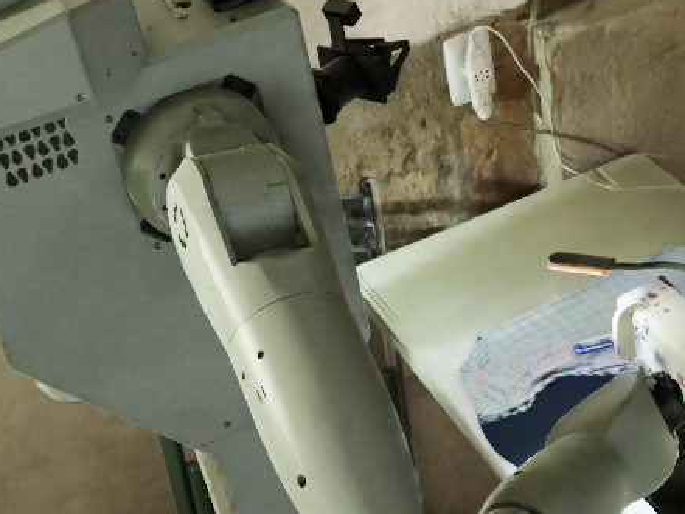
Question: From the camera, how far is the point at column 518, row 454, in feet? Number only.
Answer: 5.8

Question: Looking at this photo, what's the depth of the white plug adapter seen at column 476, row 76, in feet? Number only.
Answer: 7.0

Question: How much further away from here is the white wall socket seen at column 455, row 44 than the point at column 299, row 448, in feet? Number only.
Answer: 3.4

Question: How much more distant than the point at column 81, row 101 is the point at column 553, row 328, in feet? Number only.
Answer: 2.3

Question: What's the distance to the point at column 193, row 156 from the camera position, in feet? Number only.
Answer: 4.1

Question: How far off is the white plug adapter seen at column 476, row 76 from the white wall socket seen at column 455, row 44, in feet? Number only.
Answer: 0.2

